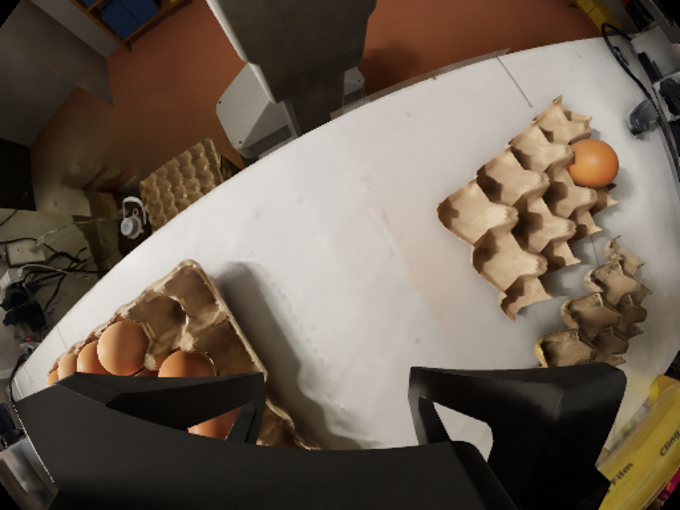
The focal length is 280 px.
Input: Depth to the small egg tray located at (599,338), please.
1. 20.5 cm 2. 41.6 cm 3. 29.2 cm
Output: 1
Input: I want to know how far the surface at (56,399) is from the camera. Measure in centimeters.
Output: 2.4 cm.
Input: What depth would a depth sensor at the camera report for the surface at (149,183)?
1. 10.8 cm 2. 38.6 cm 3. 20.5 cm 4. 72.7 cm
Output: 4
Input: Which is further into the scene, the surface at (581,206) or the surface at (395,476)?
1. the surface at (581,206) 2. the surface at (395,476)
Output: 1
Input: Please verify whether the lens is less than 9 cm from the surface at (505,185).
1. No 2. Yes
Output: 1
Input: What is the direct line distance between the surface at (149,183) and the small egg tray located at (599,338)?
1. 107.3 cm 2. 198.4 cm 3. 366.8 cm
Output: 1
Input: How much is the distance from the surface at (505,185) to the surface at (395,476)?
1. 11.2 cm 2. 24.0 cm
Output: 2
